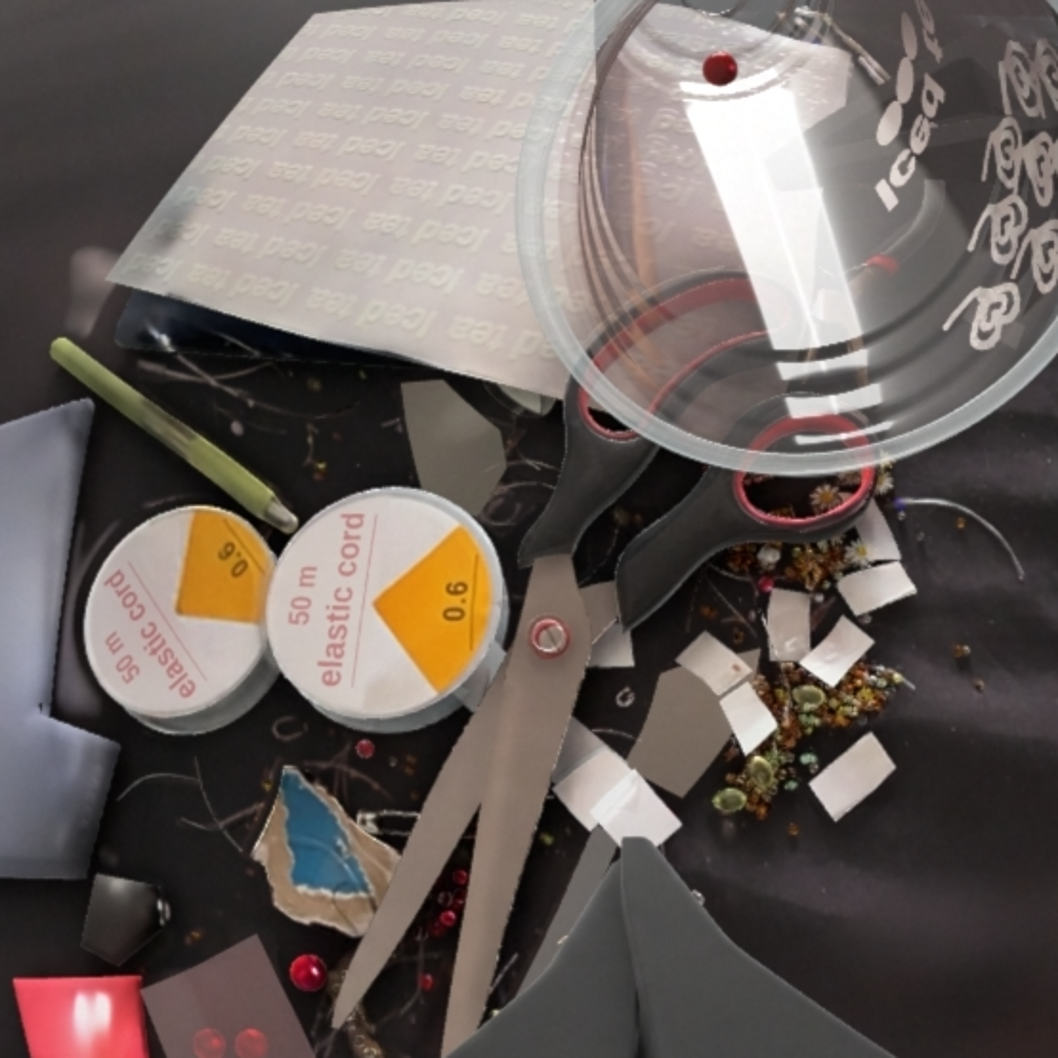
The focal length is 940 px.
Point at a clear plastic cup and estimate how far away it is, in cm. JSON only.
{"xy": [909, 126], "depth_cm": 16.8}
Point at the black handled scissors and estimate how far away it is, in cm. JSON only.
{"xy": [545, 661], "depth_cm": 23.2}
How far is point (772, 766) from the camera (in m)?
0.227
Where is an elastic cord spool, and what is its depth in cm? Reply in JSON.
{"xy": [428, 577], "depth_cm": 23.9}
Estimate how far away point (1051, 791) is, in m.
0.224
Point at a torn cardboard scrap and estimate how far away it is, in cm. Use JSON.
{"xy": [344, 862], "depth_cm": 21.9}
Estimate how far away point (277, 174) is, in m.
0.280
